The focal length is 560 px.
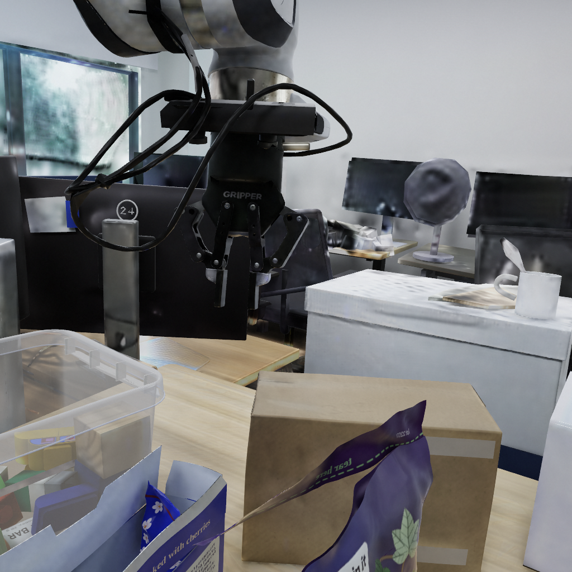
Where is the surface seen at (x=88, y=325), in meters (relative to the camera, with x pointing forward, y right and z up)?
(1.259, -0.445, -0.090)

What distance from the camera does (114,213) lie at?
1.16 metres

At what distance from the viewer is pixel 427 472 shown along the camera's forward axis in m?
0.39

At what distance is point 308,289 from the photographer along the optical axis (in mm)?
1158

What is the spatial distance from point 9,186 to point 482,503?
99.4 cm

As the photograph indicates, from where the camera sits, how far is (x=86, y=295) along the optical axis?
1.22 m

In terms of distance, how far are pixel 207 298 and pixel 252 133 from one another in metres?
0.79

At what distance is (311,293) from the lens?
3.790ft

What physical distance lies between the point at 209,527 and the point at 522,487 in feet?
1.59

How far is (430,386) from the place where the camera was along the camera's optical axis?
1.956 ft

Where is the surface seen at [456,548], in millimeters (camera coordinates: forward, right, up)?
(542, 165, -255)

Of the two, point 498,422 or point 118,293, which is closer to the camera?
point 498,422

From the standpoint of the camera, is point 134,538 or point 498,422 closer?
point 134,538

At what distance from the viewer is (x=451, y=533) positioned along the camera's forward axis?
21.20 inches

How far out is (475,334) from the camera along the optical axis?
39.12 inches

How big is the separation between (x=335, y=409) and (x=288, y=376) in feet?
0.28

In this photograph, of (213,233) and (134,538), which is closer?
(134,538)
